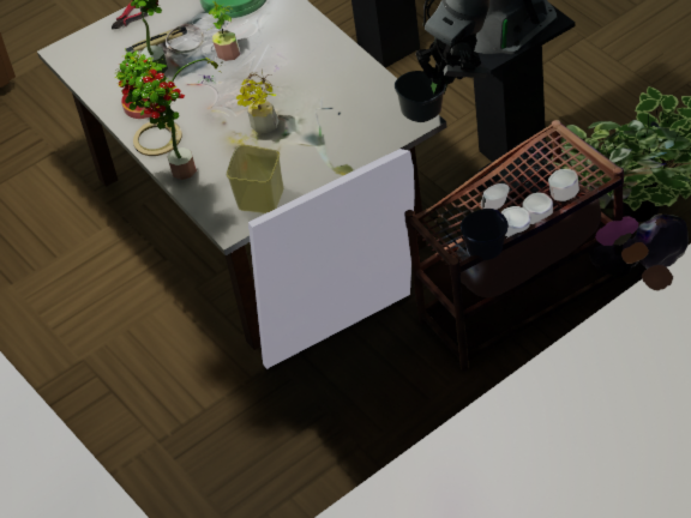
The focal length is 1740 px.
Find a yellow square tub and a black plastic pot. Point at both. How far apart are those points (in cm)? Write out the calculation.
Yellow square tub: pixel (246, 170), depth ≈ 353.2 cm
Black plastic pot: pixel (416, 89), depth ≈ 348.6 cm
Difference in the image plane ≈ 38.2 cm
Depth difference = 353.2 - 348.6 = 4.6 cm
Total distance = sqrt(difference in the image plane^2 + depth difference^2) = sqrt(38.2^2 + 4.6^2) = 38.5 cm
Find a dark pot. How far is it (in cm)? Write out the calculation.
Position in the image: (487, 221)
Edge pixels: (484, 208), (484, 260)
Apparent span = 260 - 208 = 52 px
True span ≈ 10.5 cm
Depth = focal length * true span / apparent span = 1740 * 10.5 / 52 = 351.3 cm
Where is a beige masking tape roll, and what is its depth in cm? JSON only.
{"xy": [160, 150], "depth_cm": 363.1}
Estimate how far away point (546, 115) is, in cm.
421.1
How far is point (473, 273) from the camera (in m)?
3.54
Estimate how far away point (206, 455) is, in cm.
360.5
